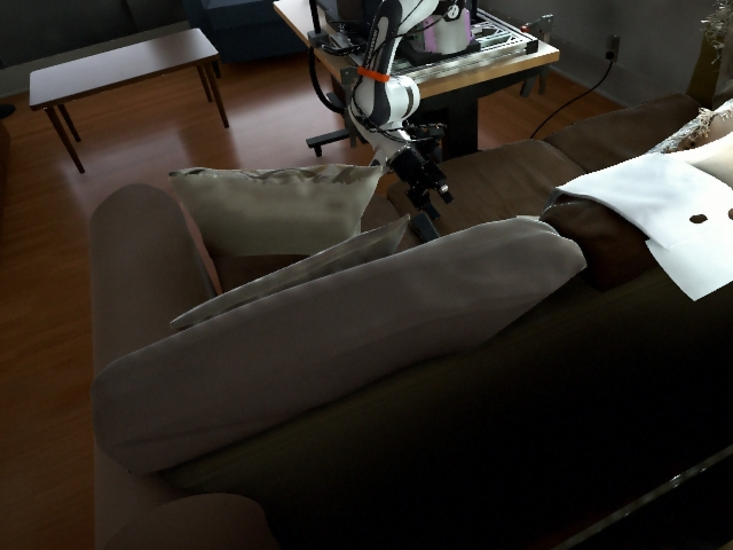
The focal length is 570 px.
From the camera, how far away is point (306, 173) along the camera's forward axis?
1153 millimetres

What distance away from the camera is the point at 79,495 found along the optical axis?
5.193 feet

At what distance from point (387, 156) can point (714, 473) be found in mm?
1034

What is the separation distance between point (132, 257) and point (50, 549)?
0.90 meters

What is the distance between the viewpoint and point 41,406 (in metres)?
1.85

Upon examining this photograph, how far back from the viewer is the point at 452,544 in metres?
1.14

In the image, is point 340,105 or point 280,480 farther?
point 340,105

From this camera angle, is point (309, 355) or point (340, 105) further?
point (340, 105)

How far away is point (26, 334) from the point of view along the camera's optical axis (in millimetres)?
2124

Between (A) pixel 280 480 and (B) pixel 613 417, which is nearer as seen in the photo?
(A) pixel 280 480

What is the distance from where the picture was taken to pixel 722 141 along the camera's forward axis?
0.98 metres

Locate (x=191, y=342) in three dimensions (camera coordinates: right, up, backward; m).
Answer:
(-0.220, -0.084, -0.713)

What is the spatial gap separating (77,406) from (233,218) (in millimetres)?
1063

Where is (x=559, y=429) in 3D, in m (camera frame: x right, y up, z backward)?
(0.347, -0.277, -1.020)

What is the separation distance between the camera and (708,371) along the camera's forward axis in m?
1.12

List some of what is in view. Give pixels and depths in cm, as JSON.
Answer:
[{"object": "white cloth", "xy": [661, 196], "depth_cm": 86.7}]

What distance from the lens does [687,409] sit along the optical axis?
119.3cm

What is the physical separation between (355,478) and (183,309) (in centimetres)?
43.8
